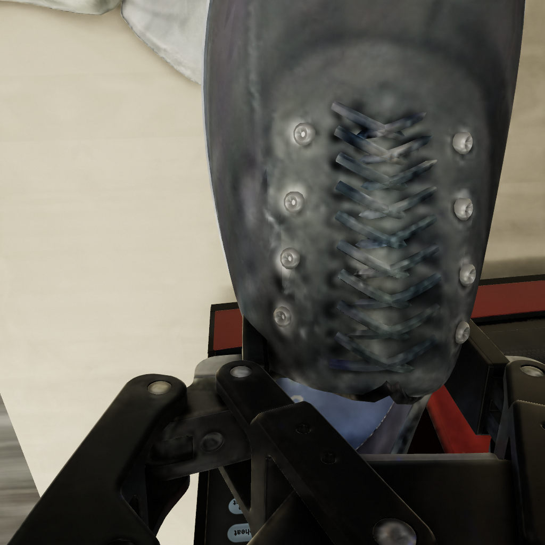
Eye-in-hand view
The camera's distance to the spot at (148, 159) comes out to 370 mm.
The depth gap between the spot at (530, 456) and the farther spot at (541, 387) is 29 mm.
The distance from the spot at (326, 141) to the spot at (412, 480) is 77 mm.
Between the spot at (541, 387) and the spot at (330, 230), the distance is 60 mm.
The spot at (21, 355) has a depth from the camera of 455 mm.
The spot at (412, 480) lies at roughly 95 mm from the camera.
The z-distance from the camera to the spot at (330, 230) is 127 mm.
